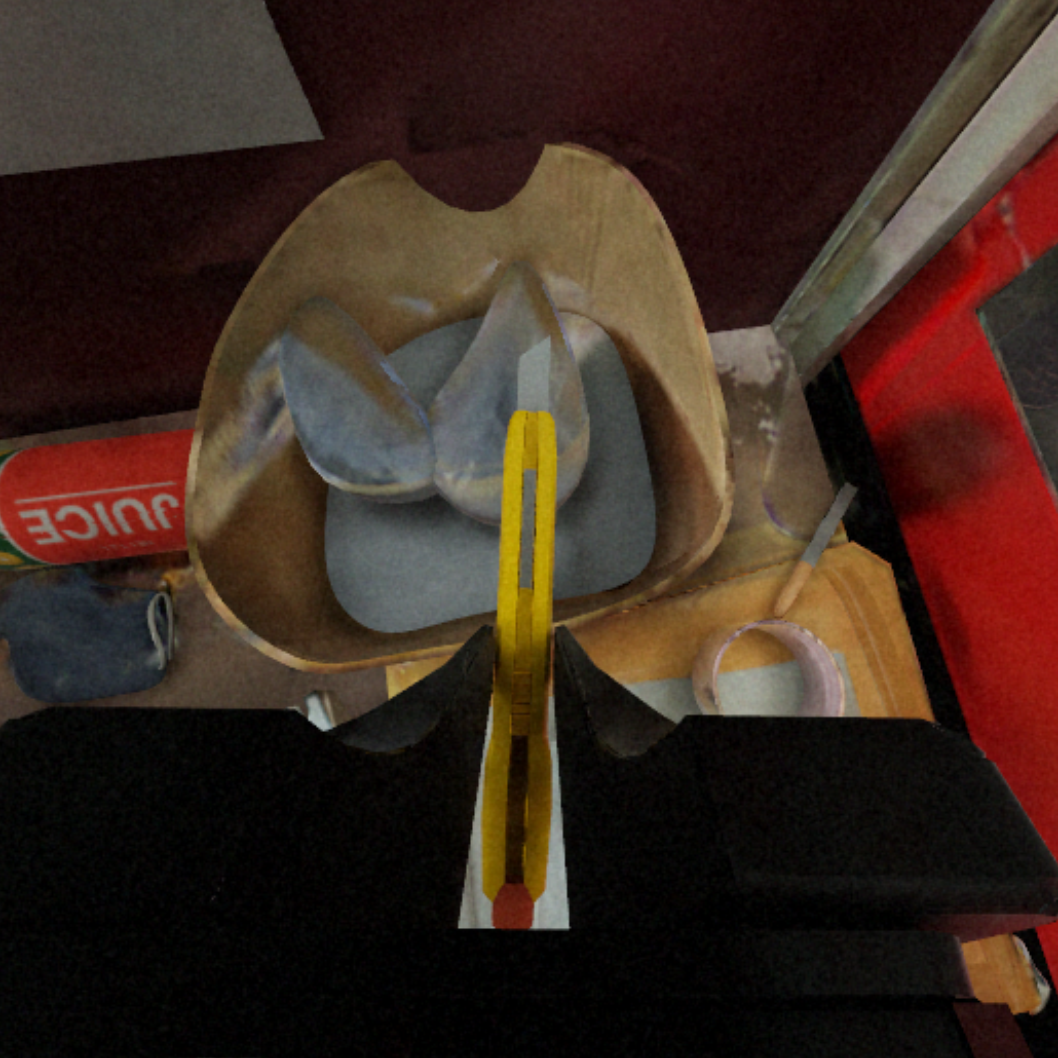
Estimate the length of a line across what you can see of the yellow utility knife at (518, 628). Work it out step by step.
Physical size: about 15.0 cm
Opposite edges: (515, 874), (522, 355)
Size in the image = sqrt((522 - 515)^2 + (874 - 355)^2) = 519 px
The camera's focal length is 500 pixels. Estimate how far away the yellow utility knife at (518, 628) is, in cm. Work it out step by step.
Distance = focal length * physical size / size in the image = 500 * 15.0 / 519 = 14.5 cm
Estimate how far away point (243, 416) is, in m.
0.249
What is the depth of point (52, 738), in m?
0.031
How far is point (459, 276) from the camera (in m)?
0.331
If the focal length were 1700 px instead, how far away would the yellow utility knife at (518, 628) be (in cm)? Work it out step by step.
Distance = focal length * physical size / size in the image = 1700 * 15.0 / 519 = 49.1 cm
